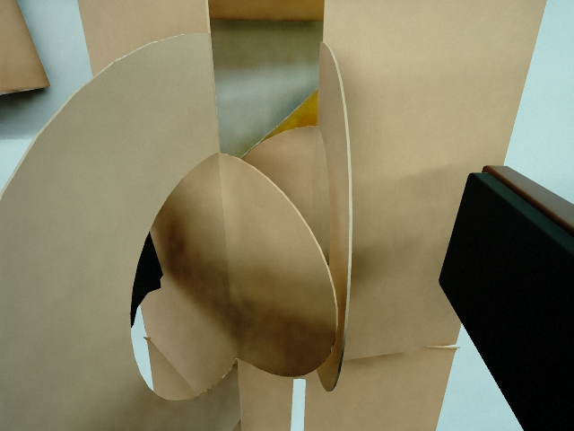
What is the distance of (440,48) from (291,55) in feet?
0.296

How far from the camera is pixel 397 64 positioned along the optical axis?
69 mm

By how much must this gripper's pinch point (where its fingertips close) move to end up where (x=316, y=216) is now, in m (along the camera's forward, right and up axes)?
(0.011, 0.004, 0.002)

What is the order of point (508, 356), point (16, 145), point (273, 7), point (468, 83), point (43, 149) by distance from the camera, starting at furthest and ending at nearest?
point (16, 145)
point (273, 7)
point (468, 83)
point (508, 356)
point (43, 149)

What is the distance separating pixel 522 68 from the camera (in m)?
0.075

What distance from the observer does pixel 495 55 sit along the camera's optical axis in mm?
73

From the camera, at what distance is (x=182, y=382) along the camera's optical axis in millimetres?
104

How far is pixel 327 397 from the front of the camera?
0.104m

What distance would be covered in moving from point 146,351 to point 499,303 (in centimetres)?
21.5

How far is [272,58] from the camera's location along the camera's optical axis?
0.149m

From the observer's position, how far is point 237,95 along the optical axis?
155mm

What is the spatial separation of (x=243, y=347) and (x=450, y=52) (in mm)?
70

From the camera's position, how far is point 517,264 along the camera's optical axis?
1.92 inches

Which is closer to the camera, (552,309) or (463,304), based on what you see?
(552,309)

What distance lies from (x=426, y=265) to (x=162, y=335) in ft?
0.240

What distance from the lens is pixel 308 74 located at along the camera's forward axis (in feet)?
0.496

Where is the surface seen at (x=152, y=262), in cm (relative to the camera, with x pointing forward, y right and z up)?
(7.0, -2.7, -0.9)

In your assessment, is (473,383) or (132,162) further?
(473,383)

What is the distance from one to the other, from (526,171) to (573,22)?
6.2 centimetres

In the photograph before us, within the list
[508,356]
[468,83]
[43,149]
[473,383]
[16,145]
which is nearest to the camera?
[43,149]

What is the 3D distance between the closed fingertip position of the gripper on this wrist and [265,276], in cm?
1.7

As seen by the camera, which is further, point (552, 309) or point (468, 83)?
point (468, 83)

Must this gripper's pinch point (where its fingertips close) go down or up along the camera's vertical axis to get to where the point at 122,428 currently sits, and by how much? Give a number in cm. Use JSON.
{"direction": "down", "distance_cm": 2.2}

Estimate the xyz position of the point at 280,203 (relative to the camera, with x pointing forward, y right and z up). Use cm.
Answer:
(4.6, -0.1, 0.2)

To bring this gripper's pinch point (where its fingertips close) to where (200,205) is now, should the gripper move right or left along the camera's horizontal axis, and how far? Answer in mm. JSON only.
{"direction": "left", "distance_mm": 17}

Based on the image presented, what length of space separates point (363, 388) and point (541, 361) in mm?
69

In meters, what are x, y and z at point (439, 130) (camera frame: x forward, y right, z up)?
(0.077, 0.033, 0.019)
